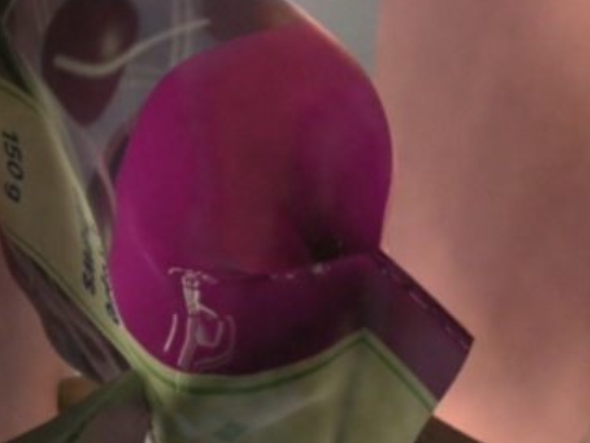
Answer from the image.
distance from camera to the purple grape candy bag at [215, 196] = 0.083m.
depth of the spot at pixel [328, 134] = 0.093m.
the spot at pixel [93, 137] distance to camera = 0.098m.
